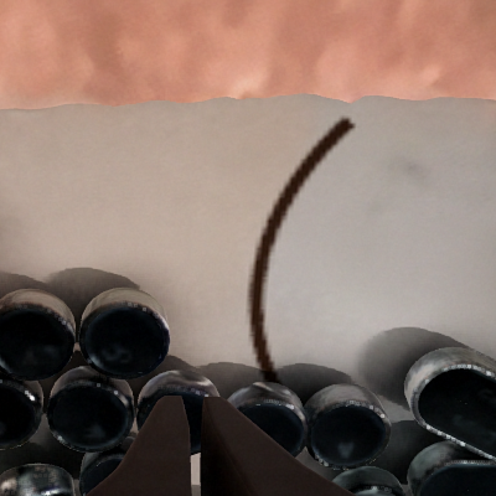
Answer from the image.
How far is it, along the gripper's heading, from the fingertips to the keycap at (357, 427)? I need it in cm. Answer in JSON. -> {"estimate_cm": 3.3}
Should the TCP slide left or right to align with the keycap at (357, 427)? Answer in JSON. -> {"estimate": "right"}
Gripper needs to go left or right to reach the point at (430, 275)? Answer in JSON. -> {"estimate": "right"}
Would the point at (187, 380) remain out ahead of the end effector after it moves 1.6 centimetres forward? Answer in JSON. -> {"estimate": true}
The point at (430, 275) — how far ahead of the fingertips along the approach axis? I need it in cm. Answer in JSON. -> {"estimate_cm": 4.2}
